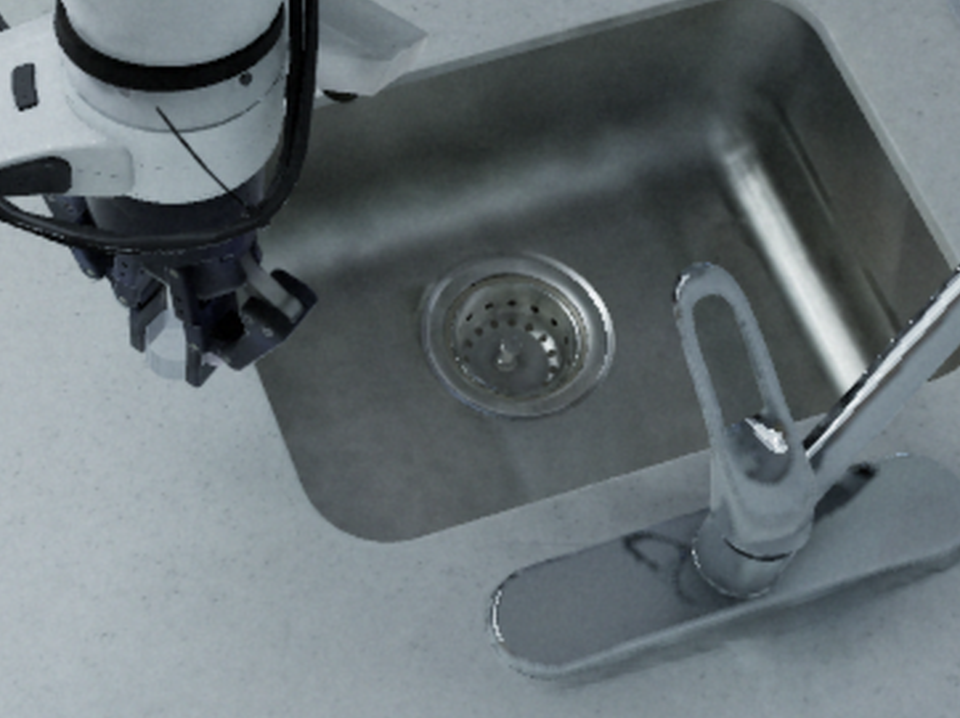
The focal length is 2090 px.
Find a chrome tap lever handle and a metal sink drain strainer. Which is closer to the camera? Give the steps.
Chrome tap lever handle: pixel (765, 486), depth ≈ 94.2 cm
Metal sink drain strainer: pixel (518, 359), depth ≈ 129.1 cm
Compare the depths: 94.2 < 129.1
Answer: chrome tap lever handle
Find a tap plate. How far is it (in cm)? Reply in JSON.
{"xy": [629, 615], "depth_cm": 100.6}
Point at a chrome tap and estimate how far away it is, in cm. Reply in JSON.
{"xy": [865, 409], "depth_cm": 98.0}
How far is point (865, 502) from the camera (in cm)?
103.6
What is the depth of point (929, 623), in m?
1.025
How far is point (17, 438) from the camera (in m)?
1.059
